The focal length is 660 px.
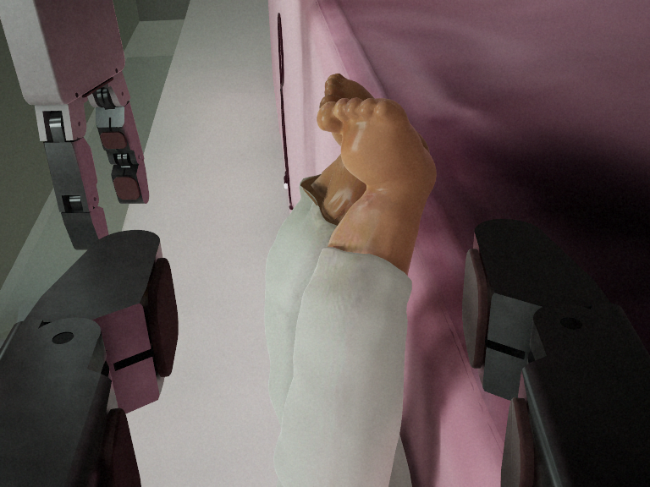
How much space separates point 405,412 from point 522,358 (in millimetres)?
179

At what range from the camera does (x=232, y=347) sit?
152.5 centimetres

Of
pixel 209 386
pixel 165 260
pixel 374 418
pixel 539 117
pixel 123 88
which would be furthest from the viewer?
pixel 209 386

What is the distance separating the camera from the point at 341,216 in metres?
0.325

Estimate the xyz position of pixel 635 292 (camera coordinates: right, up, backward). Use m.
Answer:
(0.160, -0.026, -0.338)

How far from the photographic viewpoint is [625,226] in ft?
1.327

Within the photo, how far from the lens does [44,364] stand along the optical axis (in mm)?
148

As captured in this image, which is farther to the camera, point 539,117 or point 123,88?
point 123,88

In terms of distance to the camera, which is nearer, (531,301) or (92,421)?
(92,421)

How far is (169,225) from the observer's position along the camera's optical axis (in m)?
2.002

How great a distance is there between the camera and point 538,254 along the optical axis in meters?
0.189

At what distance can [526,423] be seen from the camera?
13.1cm

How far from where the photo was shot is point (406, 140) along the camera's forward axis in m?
0.259

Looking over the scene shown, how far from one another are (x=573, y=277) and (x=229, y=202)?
1982mm

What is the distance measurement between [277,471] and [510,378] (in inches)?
5.70

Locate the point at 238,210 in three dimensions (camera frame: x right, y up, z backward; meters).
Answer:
(-0.274, 0.106, -2.075)

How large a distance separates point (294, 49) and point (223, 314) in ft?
2.405
